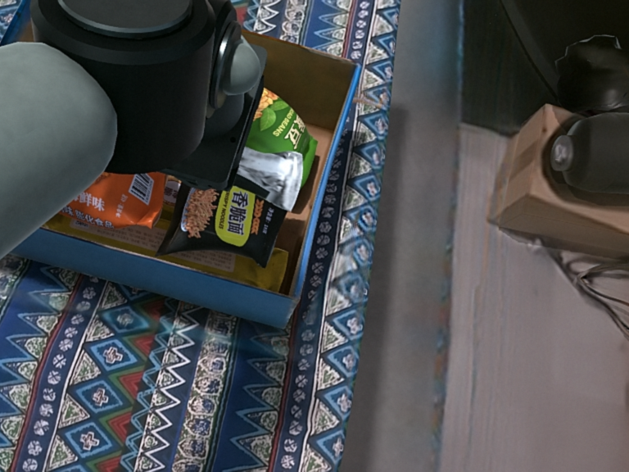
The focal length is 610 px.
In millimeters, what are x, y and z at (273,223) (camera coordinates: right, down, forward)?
(-37, -11, 533)

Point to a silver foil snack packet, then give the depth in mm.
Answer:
[267, 177], 473 mm

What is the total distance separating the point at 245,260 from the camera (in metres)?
0.556

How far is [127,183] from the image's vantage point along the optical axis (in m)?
0.516

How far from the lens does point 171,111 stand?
0.709ft

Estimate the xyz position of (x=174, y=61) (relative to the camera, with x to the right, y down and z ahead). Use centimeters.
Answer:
(-4.7, -5.8, 20.0)

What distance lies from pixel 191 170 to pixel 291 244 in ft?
0.811

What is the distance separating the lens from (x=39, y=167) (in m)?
0.175

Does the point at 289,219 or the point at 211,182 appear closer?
the point at 211,182

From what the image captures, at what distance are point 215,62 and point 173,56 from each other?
0.070 meters

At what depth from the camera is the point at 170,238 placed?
53.8 centimetres

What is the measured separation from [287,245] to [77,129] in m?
0.428

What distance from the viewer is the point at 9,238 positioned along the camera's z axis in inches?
6.91

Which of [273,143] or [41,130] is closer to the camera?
[41,130]

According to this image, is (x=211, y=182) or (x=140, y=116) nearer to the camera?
(x=140, y=116)

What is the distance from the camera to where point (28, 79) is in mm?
177

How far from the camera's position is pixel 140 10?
202 millimetres

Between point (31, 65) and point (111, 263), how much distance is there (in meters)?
0.349
